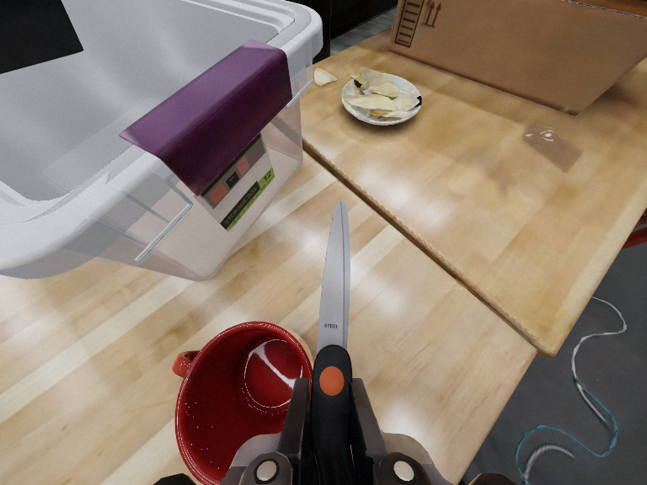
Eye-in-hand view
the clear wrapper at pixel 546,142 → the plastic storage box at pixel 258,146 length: 45 cm.
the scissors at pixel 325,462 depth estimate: 7 cm.
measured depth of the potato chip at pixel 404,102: 34 cm.
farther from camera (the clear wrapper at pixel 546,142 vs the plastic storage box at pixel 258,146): The clear wrapper.
